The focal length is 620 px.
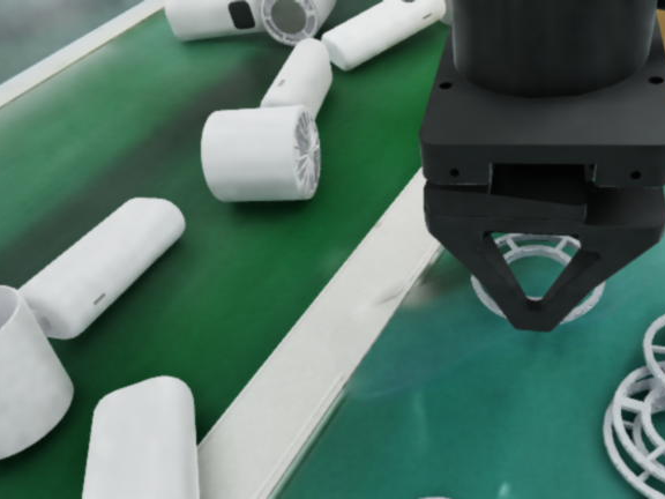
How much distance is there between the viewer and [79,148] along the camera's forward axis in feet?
1.57

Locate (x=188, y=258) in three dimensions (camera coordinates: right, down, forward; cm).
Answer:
(-8.1, 0.5, 35.5)

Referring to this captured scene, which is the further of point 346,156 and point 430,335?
point 346,156

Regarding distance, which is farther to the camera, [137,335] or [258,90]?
[258,90]

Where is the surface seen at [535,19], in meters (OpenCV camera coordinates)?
(0.051, -0.059, 0.157)

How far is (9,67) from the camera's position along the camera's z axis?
62.9cm

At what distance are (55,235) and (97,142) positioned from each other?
109 mm

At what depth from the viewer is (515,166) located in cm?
18.6

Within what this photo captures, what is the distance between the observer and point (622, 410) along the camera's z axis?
0.23 metres

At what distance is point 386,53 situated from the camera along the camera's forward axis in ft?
1.64

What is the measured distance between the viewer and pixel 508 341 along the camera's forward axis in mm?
266

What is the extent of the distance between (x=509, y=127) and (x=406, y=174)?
212 millimetres

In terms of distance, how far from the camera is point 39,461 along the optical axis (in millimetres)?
272

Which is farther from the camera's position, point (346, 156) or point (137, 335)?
point (346, 156)

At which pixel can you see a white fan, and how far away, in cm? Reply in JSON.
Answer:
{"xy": [279, 138], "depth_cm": 33.8}

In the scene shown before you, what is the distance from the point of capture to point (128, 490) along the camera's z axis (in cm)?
21.3

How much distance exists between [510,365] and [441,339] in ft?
0.10

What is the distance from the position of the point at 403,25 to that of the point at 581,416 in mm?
342
